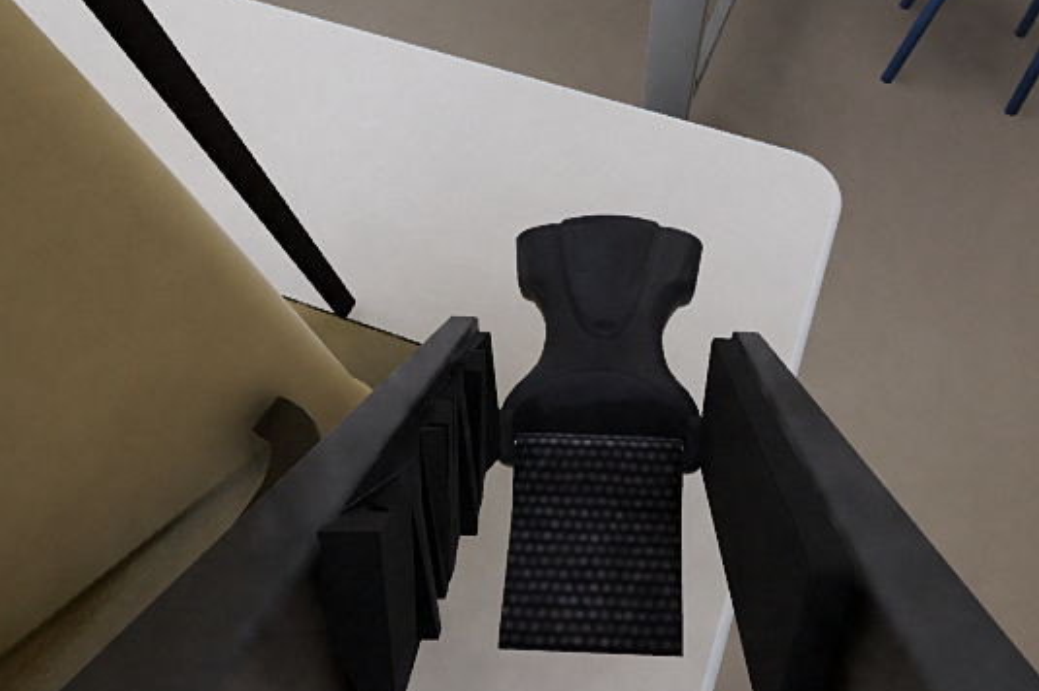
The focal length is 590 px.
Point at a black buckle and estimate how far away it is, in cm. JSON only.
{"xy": [608, 315], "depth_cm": 9.2}
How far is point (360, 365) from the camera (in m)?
0.21
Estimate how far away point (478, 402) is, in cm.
7.0
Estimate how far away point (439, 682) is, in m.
0.17
